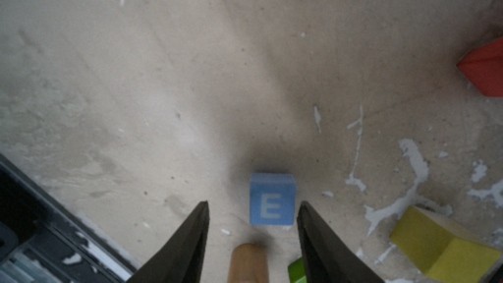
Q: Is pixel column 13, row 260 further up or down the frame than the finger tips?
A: down
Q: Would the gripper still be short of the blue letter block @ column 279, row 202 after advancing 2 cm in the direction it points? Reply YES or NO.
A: NO
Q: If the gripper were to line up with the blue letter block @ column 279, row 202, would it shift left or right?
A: right
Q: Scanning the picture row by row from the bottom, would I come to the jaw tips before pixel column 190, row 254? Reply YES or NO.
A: NO
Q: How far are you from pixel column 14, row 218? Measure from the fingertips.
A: ~16.7 cm
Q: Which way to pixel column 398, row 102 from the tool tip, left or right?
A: right
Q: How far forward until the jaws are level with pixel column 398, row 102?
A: ~4.0 cm
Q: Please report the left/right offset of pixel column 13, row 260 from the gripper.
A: left by 20.8 cm
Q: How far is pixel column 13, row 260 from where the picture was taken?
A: ~15.0 cm
